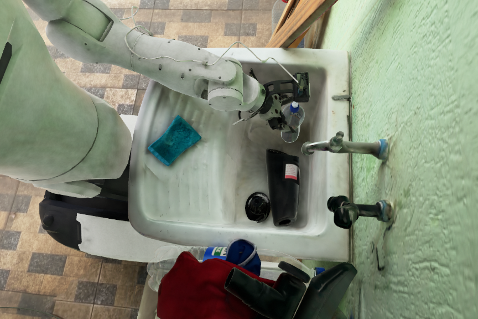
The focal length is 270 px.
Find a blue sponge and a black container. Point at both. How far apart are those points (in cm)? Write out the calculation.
Blue sponge: pixel (177, 142), depth ≈ 66.3 cm
Black container: pixel (282, 167), depth ≈ 79.4 cm
Offset across the image ≈ 27.9 cm
Depth offset = 79.4 - 66.3 = 13.1 cm
Straight-line distance = √(offset across the image² + depth offset²) = √(27.9² + 13.1²) = 30.8 cm
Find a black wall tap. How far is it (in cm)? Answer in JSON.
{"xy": [384, 205], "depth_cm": 37.5}
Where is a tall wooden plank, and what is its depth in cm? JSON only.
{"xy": [305, 12], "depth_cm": 55.4}
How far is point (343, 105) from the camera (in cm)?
63.0
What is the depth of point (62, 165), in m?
0.52
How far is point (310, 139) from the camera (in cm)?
86.6
